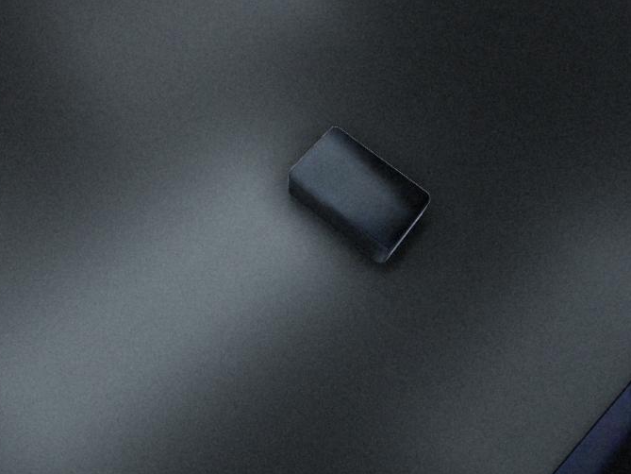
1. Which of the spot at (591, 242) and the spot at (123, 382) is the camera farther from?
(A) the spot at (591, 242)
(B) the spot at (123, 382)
A
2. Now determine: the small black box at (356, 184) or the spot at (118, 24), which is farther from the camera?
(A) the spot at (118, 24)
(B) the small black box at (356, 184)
A
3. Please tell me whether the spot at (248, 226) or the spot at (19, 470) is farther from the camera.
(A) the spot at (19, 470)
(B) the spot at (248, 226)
B
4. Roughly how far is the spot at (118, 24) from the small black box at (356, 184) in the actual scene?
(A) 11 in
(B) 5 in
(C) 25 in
B
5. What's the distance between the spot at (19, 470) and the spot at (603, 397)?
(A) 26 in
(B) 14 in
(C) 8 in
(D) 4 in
C
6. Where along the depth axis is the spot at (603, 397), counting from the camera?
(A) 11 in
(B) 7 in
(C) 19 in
B
